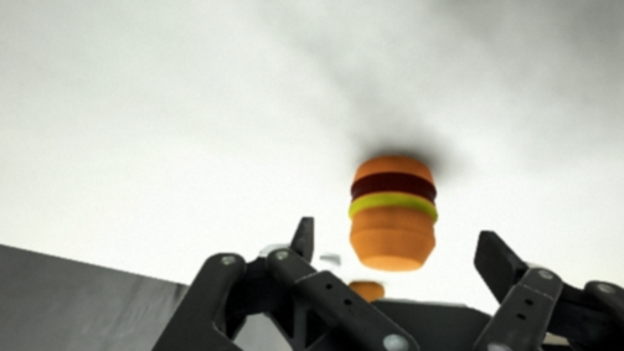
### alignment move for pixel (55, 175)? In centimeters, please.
left: 27.0 and up: 0.8

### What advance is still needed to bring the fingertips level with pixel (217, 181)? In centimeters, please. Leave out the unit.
6.2

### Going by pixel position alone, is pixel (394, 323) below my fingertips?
yes

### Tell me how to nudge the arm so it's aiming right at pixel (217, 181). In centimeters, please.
left: 12.7 and up: 0.9

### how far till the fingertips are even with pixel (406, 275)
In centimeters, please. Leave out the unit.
24.4

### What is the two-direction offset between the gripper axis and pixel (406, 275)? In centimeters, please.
right: 5.6 and down: 19.4

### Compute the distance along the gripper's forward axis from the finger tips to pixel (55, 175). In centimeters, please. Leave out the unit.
7.7

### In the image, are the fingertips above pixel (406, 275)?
yes

